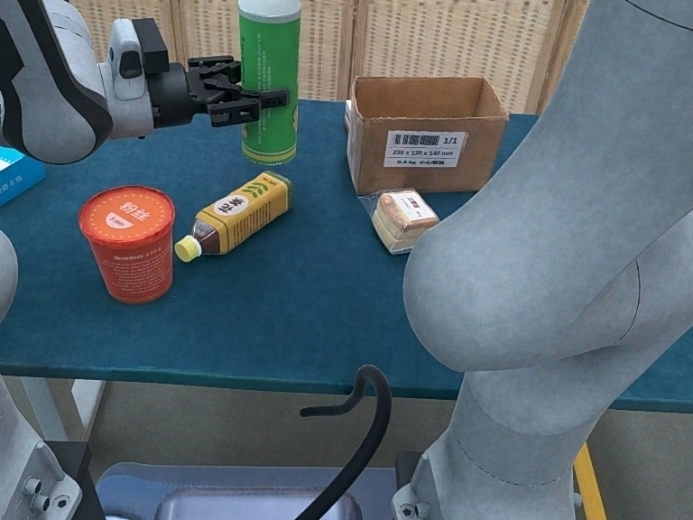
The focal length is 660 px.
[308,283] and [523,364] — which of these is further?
[308,283]

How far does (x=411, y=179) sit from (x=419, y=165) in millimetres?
29

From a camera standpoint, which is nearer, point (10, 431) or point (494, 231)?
point (494, 231)

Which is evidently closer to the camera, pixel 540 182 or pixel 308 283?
pixel 540 182

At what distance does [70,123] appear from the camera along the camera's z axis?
0.617 m

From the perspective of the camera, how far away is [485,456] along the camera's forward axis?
54.1 cm

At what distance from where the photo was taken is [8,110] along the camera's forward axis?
59.6cm

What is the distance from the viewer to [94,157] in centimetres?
113.0

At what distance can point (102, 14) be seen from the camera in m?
1.914

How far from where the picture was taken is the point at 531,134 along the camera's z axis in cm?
39.3

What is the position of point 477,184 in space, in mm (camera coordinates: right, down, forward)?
(223, -128, 1124)

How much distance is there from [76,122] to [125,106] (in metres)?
0.135

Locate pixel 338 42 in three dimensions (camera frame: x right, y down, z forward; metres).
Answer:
(-0.022, -0.609, 1.854)

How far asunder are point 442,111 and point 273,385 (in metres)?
0.609

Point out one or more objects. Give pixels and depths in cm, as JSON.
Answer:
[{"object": "green chips can", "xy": [261, 71], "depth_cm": 79.3}, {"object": "yellow tea bottle", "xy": [217, 233], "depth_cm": 92.6}, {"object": "wrapped sandwich pack", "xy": [407, 207], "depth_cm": 98.6}, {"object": "brown cardboard box", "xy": [439, 120], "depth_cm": 102.4}, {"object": "red canister", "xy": [139, 267], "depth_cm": 83.4}]

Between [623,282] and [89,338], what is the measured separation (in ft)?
2.168

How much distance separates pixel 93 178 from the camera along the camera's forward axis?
1.086 meters

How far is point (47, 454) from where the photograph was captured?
618 mm
